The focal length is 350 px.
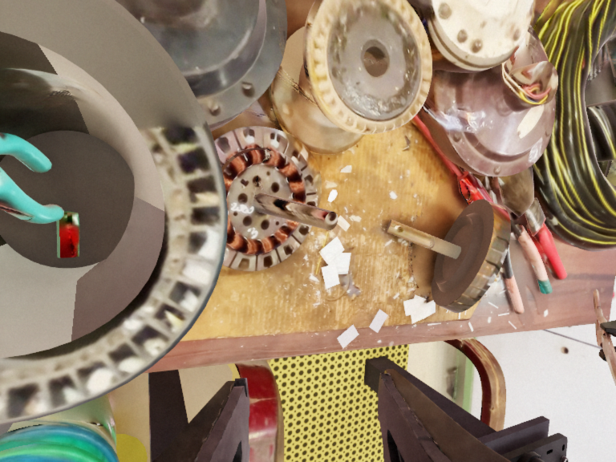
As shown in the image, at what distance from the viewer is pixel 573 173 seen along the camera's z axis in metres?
0.476

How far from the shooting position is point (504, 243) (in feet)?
1.128

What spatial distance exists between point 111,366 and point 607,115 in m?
0.628

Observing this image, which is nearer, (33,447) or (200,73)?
(200,73)

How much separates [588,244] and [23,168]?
696 mm

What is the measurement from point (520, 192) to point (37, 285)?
524 mm

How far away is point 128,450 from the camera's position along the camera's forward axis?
1.030 metres

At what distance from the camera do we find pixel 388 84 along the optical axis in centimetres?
29.7

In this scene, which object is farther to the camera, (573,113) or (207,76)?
(573,113)

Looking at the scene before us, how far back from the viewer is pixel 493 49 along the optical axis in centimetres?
34.7

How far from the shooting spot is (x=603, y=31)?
0.475 meters

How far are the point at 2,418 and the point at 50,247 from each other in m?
0.162

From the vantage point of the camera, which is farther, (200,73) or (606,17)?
(606,17)

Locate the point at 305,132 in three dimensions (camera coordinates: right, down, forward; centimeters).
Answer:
(-0.3, -9.9, 35.4)

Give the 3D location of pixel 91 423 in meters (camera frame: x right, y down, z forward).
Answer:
(-0.414, 0.367, 0.671)

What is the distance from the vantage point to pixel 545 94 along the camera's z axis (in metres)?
0.370

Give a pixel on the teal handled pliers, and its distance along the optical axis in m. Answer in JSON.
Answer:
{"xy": [17, 198], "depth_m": 0.195}

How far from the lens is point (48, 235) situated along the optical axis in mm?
262
